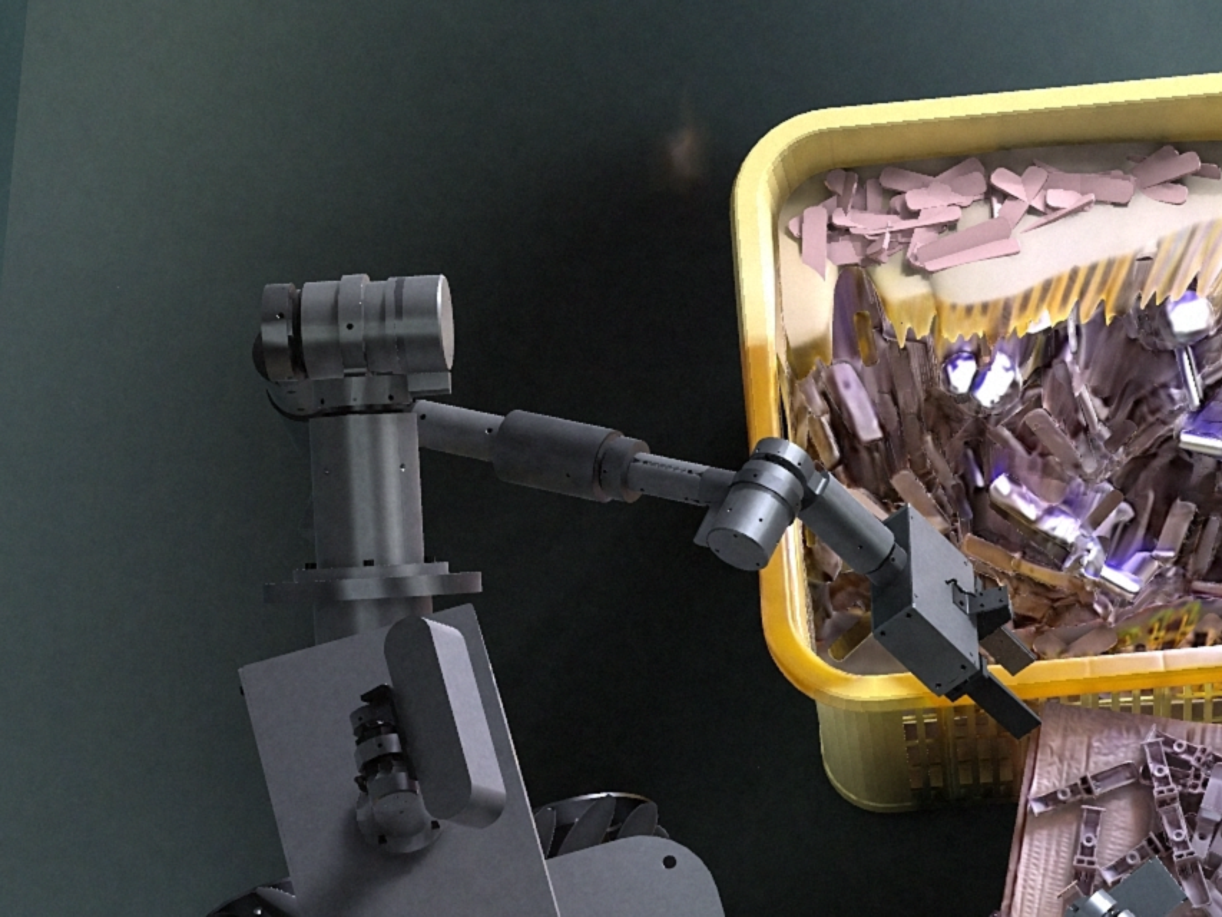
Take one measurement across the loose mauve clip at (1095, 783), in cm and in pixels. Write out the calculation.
Physical span: about 10.0 cm
Endpoints: (1031, 805), (1138, 769)
Span in the image = sqrt((1138 - 1031)^2 + (805 - 769)^2) = 113 px
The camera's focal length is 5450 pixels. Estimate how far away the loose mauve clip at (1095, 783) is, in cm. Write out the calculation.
Depth = focal length * physical span / span in the image = 5450 * 10.0 / 113 = 482.3 cm
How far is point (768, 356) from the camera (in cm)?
491.5
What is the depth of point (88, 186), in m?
5.447
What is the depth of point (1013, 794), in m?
5.088
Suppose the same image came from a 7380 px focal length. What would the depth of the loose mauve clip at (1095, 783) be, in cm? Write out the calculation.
Depth = focal length * physical span / span in the image = 7380 * 10.0 / 113 = 653.1 cm
